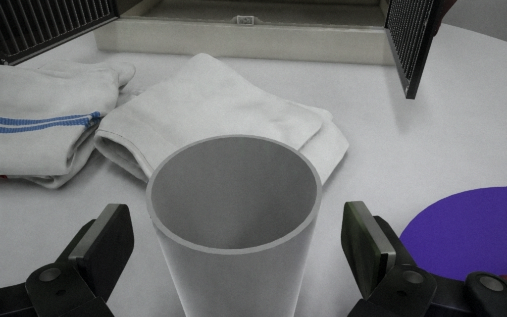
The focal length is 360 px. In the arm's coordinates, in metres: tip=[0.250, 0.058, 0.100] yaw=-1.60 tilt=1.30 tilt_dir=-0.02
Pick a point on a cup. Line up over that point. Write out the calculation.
Cup: pixel (254, 220)
Where the gripper would land: (243, 308)
Offset right in the picture ≈ 0.007 m
Offset up in the picture ≈ 0.016 m
Picture right, in the arm's axes = (cos(yaw), sin(yaw)) = (cos(-1.60), sin(-1.60)) = (-0.029, -1.000)
Picture up, in the arm's axes = (-sin(yaw), cos(yaw)) = (1.000, -0.029)
Move = offset right × picture right + offset up × picture up = 0.007 × (-0.029, -1.000) + 0.016 × (1.000, -0.029) = (0.016, -0.007) m
New position = tip + move = (0.250, 0.058) + (0.016, -0.007) = (0.266, 0.051) m
Distance to move = √(0.016² + (-0.007)²) = 0.017 m
Lined up already (within 0.02 m)? 0.017 < 0.02, so yes
